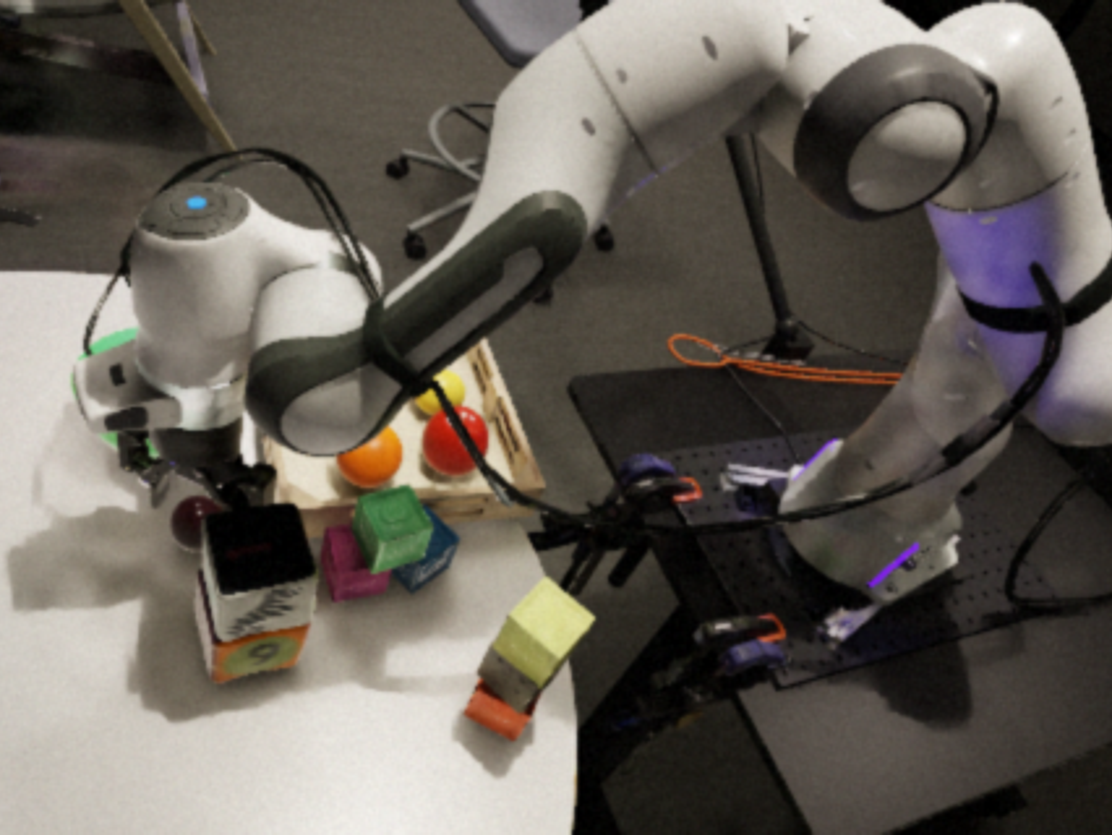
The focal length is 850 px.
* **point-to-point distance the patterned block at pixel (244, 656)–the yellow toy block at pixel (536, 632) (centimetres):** 25
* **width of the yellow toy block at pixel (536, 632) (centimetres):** 7
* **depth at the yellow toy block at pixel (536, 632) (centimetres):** 67
